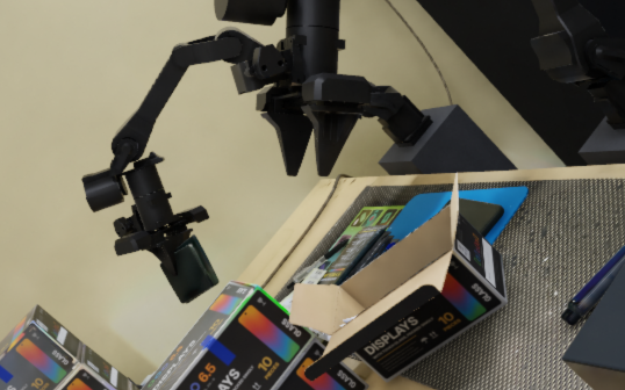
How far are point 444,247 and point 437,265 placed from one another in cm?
12.8

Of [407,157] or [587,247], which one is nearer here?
[587,247]

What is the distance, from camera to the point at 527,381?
0.96 metres

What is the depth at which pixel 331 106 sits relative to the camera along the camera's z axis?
3.116ft

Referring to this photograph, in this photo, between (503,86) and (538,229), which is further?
(503,86)

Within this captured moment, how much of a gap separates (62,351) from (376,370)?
57.2 centimetres

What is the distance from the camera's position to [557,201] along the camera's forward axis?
3.866 ft

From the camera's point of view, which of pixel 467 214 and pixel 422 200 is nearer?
pixel 467 214

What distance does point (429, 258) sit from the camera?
119.0 centimetres

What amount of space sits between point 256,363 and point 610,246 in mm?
432

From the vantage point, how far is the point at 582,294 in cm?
96.5

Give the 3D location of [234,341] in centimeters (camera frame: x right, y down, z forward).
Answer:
(-9.2, 17.3, 113.1)

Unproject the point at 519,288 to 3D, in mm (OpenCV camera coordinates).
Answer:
(240, 108, 1097)

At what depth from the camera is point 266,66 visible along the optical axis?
96.2 cm

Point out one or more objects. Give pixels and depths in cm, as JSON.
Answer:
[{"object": "open cardboard box", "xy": [479, 273], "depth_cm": 107.9}, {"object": "black packaging", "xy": [356, 246], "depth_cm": 140.8}]

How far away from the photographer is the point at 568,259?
3.487 ft

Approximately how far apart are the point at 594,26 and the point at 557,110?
130.7cm

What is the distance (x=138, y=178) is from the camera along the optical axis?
1698 mm
